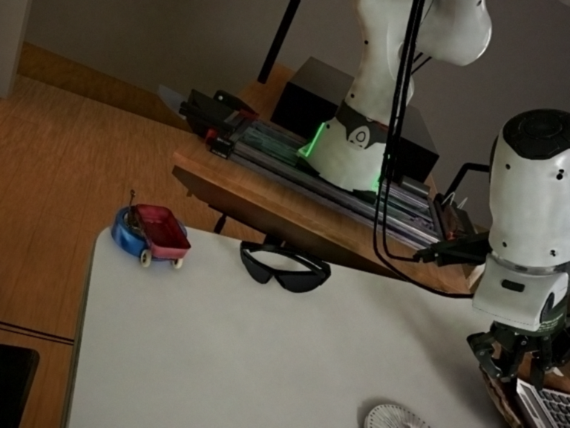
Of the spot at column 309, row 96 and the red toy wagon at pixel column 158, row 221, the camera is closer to the red toy wagon at pixel column 158, row 221.
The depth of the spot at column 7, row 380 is 0.714 metres.
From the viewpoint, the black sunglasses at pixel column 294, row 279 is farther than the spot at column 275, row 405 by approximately 0.224 metres.
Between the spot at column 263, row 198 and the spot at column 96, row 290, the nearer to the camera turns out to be the spot at column 96, row 290.
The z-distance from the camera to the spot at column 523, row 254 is 0.537 metres.
